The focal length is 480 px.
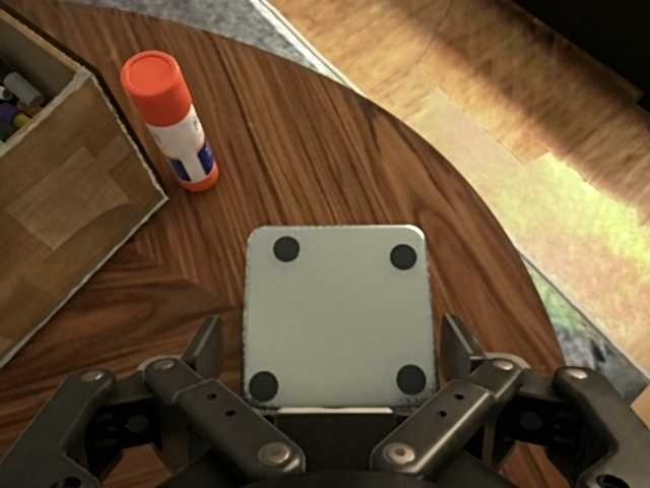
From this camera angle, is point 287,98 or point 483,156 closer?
point 287,98

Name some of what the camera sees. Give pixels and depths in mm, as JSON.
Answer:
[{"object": "glue stick", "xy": [195, 166], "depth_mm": 287}]

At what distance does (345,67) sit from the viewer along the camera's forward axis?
5.422ft

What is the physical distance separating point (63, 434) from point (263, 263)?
86 mm

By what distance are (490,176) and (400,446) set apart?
1504mm

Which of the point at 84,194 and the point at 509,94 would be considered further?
the point at 509,94

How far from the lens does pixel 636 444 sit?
0.105 m

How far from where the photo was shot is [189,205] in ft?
1.020

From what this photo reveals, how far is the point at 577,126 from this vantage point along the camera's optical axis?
156.6 centimetres

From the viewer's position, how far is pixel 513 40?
66.94 inches

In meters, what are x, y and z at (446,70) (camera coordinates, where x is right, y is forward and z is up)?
(0.417, 1.649, 0.595)

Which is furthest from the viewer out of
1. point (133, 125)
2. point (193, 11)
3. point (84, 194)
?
point (193, 11)

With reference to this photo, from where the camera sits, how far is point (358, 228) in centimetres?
18.4

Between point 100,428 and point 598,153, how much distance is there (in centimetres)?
171.4

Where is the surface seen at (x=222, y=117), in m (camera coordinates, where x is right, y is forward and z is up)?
(-0.072, 0.336, 0.089)

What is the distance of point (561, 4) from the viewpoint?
1.578m

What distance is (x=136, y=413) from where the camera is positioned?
0.442 feet

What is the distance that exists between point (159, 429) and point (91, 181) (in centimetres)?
16.0
